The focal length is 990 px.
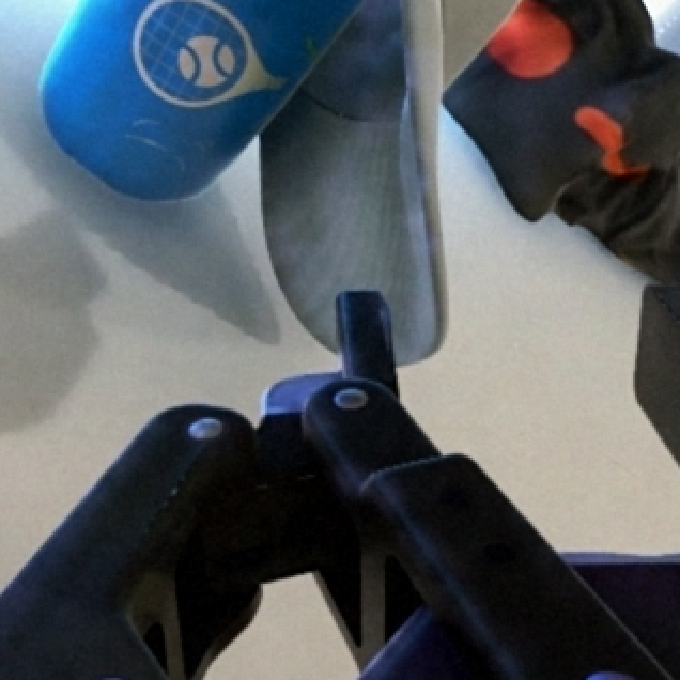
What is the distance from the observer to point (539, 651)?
81mm

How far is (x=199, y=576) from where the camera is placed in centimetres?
12.3

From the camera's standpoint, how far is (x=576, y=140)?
21.14 inches

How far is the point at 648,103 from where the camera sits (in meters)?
0.536

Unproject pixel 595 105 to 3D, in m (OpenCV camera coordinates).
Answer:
(0.138, -0.128, 0.538)

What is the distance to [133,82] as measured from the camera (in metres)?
0.290

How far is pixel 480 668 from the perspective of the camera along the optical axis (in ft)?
0.276

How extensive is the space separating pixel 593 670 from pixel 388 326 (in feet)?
0.256

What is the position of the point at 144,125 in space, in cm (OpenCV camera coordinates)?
(-6.1, -6.7, 29.8)

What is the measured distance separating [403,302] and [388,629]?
0.174m

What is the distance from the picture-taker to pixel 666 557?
103mm

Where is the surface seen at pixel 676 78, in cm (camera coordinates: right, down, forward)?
(18.2, -14.3, 54.0)

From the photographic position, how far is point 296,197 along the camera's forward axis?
334mm

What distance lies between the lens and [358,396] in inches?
4.95
